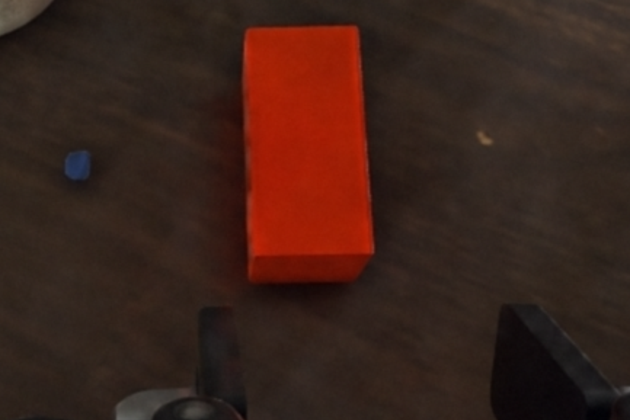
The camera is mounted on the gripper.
Operator: Is the red block near column 294, row 146 small enough across to fit a 5 centimeters opening?
Robot: yes
Operator: Roughly how long would you say the red block near column 294, row 146 is, in centimeters?
Robot: ~6.3 centimeters
Operator: Where along the depth axis is the red block near column 294, row 146, counting from the camera, in centimeters?
Robot: ~22.3 centimeters
